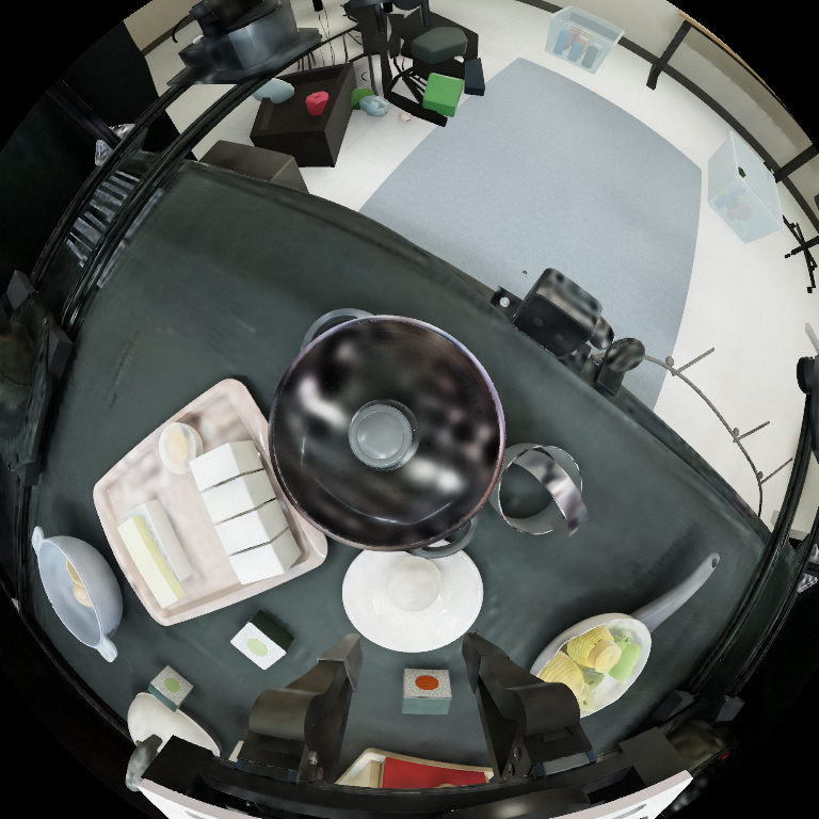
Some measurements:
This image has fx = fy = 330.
How far to the side of the end effector does the light blue container at (89, 560) lie? Give it in centimetres. Format: JSON Positive means right. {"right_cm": -30.2}
What would it take, sideways and vertically, for the arm to point at the white sushi slice at (224, 499)? Give it in centimetres. Format: JSON Count right and up as positive. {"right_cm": -11.9, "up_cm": 6.1}
Relative to the hand, does the spot at (238, 209) fall on the left or right? Format: JSON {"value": "left"}
